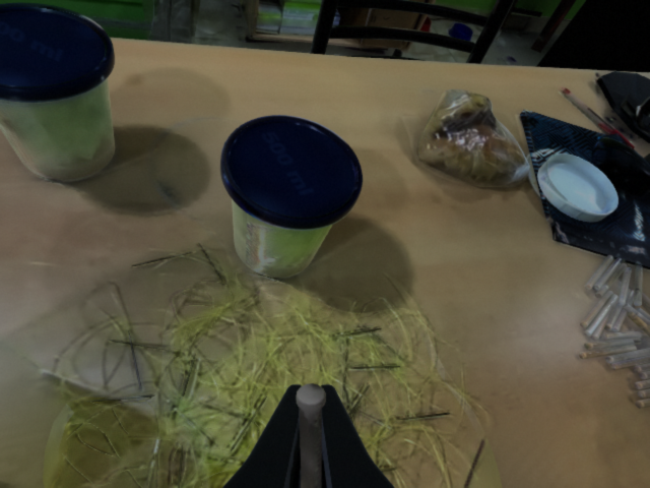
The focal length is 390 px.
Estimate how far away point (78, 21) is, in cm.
30.9
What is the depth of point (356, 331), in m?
0.33
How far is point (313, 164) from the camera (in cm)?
29.2
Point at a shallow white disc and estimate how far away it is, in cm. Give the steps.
Position in the image: (560, 179)
Edge pixels: (548, 159), (605, 216)
Apparent span = √((605 − 548)² + (216 − 159)²) = 81 px
Actual span ≈ 10.0 cm
Distance from the camera = focal length × actual span ÷ apparent span = 390 × 10.0 ÷ 81 = 48.1 cm
